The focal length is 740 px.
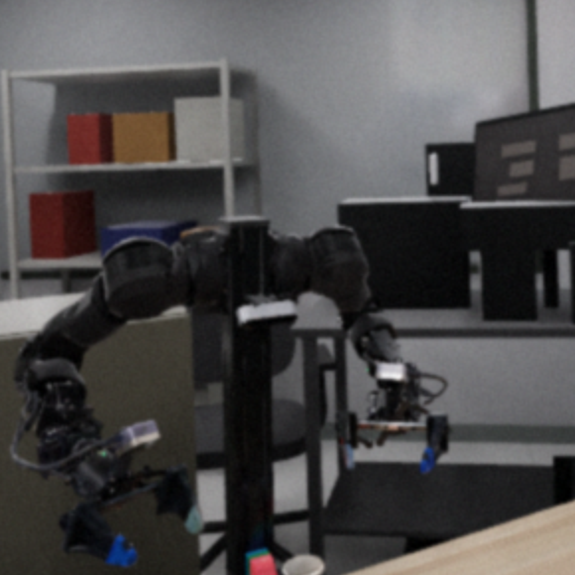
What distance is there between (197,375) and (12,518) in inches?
48.56

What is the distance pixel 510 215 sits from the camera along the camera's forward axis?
2.119 m

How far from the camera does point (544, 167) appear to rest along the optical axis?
7.301 ft

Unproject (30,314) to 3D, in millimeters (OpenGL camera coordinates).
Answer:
(-562, -46, -1764)

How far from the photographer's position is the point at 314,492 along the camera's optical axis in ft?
7.809

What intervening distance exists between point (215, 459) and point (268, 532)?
1253 millimetres

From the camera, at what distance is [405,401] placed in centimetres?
109.5

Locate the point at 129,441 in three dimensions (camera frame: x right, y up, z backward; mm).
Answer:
(-178, -172, -933)

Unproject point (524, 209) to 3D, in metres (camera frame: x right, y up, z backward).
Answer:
(0.701, 0.232, -2.105)

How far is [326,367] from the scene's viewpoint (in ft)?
8.263

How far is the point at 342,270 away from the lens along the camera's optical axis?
3.784ft

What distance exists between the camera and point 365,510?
8.219ft

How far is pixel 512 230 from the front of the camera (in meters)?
2.126

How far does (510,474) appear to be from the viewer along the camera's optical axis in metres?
2.661
